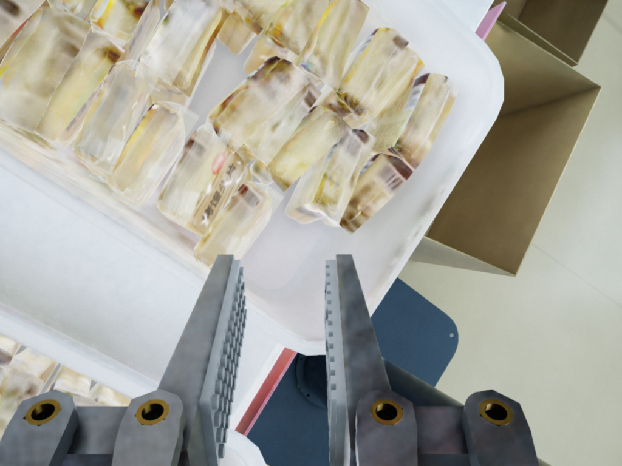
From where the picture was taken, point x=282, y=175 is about three hundred three millimetres away.
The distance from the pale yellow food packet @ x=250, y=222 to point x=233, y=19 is one hundred seventeen millimetres.
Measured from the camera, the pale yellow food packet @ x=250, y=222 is two hundred eighty-three millimetres away.
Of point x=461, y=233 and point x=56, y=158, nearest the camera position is point x=56, y=158.
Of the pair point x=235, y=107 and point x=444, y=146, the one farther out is point x=444, y=146.
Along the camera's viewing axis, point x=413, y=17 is three hundred eighteen millimetres out.
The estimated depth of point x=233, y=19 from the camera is two hundred ninety-eight millimetres.
